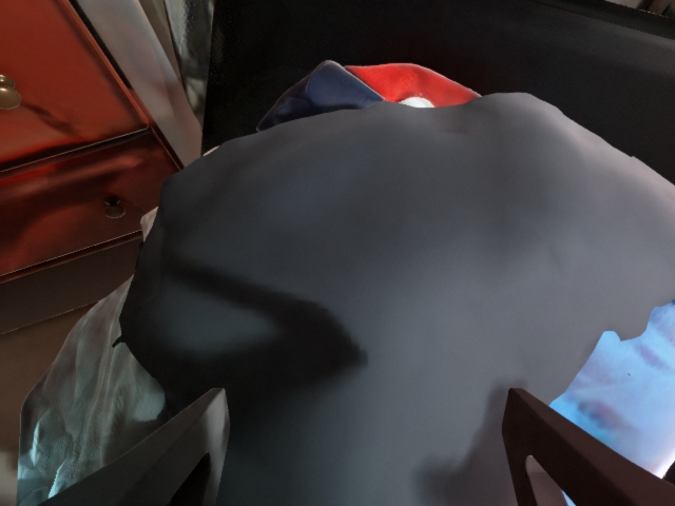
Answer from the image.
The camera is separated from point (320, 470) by 146 mm.
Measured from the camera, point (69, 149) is 535 mm away.
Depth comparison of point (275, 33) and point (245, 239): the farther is point (275, 33).
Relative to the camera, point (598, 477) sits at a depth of 68 mm.
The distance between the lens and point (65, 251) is 721 mm.
